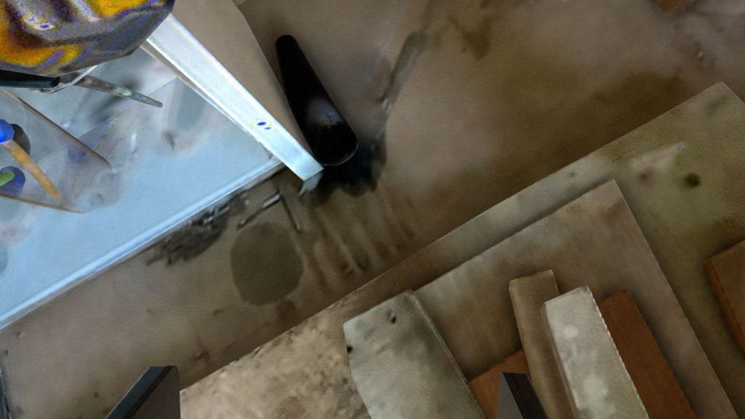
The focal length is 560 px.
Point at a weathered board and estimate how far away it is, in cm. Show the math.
Location: (393, 364)
Edges: (361, 398), (449, 352)
Span in the image = √((449 − 361)² + (398 − 352)²) = 99 px
Physical span ≈ 5.2 cm
Depth = focal length × physical span ÷ span in the image = 560 × 5.2 ÷ 99 = 29.4 cm
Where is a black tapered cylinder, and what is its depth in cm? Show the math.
Location: (299, 90)
Edges: (291, 112), (326, 90)
Span in the image = √((326 − 291)² + (112 − 90)²) = 41 px
Physical span ≈ 3.0 cm
Depth = focal length × physical span ÷ span in the image = 560 × 3.0 ÷ 41 = 41.0 cm
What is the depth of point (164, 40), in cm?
23.8
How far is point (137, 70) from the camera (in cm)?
42.5
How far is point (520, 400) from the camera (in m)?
0.130
